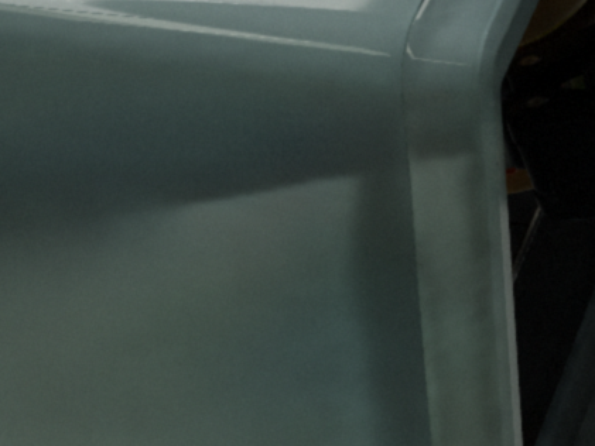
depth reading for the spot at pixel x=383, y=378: 706 millimetres
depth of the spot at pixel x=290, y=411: 720 millimetres
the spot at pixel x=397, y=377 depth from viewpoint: 705 millimetres
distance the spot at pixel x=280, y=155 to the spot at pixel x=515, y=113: 72 millimetres
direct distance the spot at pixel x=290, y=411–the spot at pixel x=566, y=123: 86 millimetres
